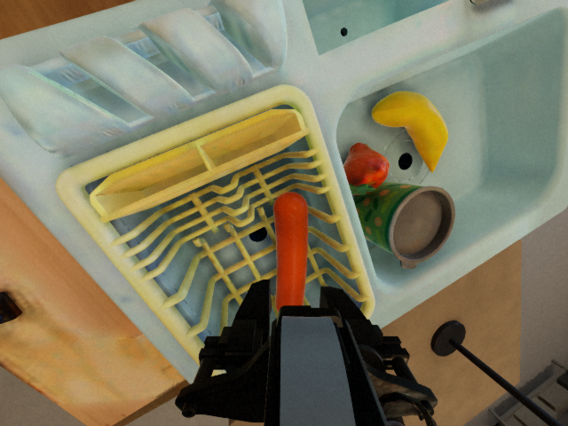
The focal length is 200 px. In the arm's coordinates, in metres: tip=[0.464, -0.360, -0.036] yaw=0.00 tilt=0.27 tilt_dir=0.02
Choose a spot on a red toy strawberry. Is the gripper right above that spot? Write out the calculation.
Red toy strawberry: at (359, 171)
Spot straight below the gripper: (286, 279)
Offset right in the picture ~ 0.058 m
Offset up in the picture ~ 0.084 m
Picture right, in the arm's axes = (cos(yaw), sin(yaw)) = (cos(0.00), sin(0.00)) = (1.000, 0.000)
Picture up, in the arm's axes = (-sin(yaw), cos(yaw)) = (0.000, 1.000)
Move = offset right * picture right + offset up * picture up = 0.058 * (1.000, 0.000) + 0.084 * (0.000, 1.000) = (0.058, 0.084) m
Target = tip + move = (0.464, -0.360) + (0.058, 0.084) = (0.522, -0.276) m
Length of the move = sqrt(0.058**2 + 0.084**2) = 0.102 m
Lined up (within 0.02 m)? 0.102 >= 0.02, so no
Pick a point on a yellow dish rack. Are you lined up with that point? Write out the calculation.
Yellow dish rack: at (246, 138)
Spot straight below the gripper: (286, 279)
Offset right in the picture ~ -0.028 m
Offset up in the picture ~ 0.106 m
Picture right, in the arm's axes = (cos(yaw), sin(yaw)) = (cos(0.00), sin(0.00)) = (1.000, 0.000)
Picture up, in the arm's axes = (-sin(yaw), cos(yaw)) = (0.000, 1.000)
Move = offset right * picture right + offset up * picture up = -0.028 * (1.000, 0.000) + 0.106 * (0.000, 1.000) = (-0.028, 0.106) m
Target = tip + move = (0.464, -0.360) + (-0.028, 0.106) = (0.436, -0.254) m
Length of the move = sqrt((-0.028)**2 + 0.106**2) = 0.110 m
Lined up (within 0.02 m)? 0.110 >= 0.02, so no
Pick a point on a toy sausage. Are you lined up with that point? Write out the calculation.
Toy sausage: at (294, 255)
Spot straight below the gripper: (286, 279)
Offset right in the picture ~ 0.005 m
Offset up in the picture ~ 0.023 m
Picture right, in the arm's axes = (cos(yaw), sin(yaw)) = (cos(0.00), sin(0.00)) = (1.000, 0.000)
Picture up, in the arm's axes = (-sin(yaw), cos(yaw)) = (0.000, 1.000)
Move = offset right * picture right + offset up * picture up = 0.005 * (1.000, 0.000) + 0.023 * (0.000, 1.000) = (0.005, 0.023) m
Target = tip + move = (0.464, -0.360) + (0.005, 0.023) = (0.469, -0.337) m
Length of the move = sqrt(0.005**2 + 0.023**2) = 0.024 m
Lined up (within 0.02 m)? 0.024 >= 0.02, so no
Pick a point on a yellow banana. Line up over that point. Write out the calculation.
Yellow banana: at (398, 110)
Spot straight below the gripper: (286, 279)
Offset right in the picture ~ 0.099 m
Offset up in the picture ~ 0.133 m
Picture right, in the arm's axes = (cos(yaw), sin(yaw)) = (cos(0.00), sin(0.00)) = (1.000, 0.000)
Picture up, in the arm's axes = (-sin(yaw), cos(yaw)) = (0.000, 1.000)
Move = offset right * picture right + offset up * picture up = 0.099 * (1.000, 0.000) + 0.133 * (0.000, 1.000) = (0.099, 0.133) m
Target = tip + move = (0.464, -0.360) + (0.099, 0.133) = (0.563, -0.227) m
Length of the move = sqrt(0.099**2 + 0.133**2) = 0.166 m
Lined up before the move (within 0.02 m)? 0.166 >= 0.02, so no
